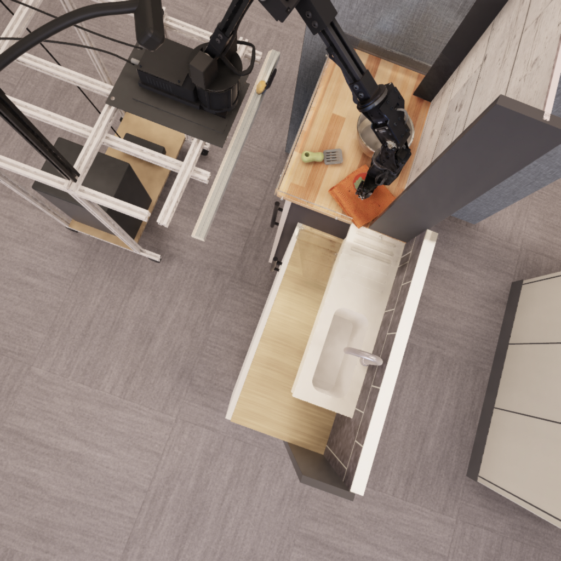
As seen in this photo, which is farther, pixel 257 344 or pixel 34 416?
pixel 34 416

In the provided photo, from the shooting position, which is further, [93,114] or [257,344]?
[93,114]

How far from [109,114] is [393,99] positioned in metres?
0.565

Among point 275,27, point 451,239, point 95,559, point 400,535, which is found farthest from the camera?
point 275,27

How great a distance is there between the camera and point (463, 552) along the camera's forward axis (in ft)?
4.134

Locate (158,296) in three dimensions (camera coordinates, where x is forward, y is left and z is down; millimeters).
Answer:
(1315, 425, 56)

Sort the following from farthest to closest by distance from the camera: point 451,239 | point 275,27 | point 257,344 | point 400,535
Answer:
point 275,27
point 451,239
point 400,535
point 257,344

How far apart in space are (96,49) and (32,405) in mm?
1068

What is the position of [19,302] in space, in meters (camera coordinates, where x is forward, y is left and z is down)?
(1.269, 0.874, 0.072)

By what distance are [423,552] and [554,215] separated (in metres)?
1.343

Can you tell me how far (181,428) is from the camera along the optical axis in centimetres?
124.7

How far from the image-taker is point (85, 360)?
1256 mm

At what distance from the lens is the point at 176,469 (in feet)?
4.014

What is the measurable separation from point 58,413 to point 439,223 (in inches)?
58.84

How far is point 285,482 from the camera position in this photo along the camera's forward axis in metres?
1.247

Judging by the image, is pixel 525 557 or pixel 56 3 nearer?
pixel 525 557

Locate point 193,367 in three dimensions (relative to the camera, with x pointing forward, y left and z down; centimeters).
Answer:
(128.4, 29.6, 29.6)

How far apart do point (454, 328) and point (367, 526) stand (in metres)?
0.740

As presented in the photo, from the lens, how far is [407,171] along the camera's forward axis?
82.2 cm

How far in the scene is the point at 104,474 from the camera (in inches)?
47.31

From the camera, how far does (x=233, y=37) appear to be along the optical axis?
2.040 ft

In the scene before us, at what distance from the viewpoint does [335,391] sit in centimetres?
78.3

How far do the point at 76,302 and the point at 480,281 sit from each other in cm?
145.6
